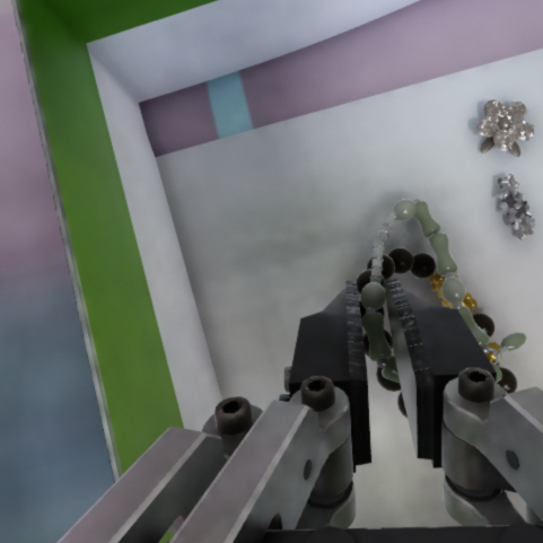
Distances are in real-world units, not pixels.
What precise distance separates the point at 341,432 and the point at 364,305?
5.9cm

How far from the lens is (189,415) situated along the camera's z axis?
12.9 centimetres

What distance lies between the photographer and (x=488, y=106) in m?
0.151

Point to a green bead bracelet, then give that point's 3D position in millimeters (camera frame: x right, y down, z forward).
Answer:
(415, 208), at (49, -21, 139)

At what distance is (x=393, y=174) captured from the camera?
0.532ft

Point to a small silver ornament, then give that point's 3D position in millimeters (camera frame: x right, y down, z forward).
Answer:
(515, 218), at (89, -19, 146)

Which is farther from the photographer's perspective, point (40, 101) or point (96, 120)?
point (96, 120)

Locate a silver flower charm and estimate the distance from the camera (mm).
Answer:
(507,121), 149 mm

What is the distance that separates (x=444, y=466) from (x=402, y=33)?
0.529 ft

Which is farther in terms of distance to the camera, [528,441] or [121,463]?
[121,463]

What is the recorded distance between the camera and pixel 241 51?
6.65 inches

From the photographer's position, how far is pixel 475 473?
6.8 cm

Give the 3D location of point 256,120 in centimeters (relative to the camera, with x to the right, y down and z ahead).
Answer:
(-0.5, -6.2, 17.5)

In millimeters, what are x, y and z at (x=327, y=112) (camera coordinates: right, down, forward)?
(24, -65, 171)

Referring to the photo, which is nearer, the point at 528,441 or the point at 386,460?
the point at 528,441

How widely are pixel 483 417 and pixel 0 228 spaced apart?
192 mm

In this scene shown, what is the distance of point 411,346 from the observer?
0.275 feet

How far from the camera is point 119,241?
0.122 m

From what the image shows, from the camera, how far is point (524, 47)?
0.523ft

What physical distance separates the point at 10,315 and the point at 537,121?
21.8 centimetres
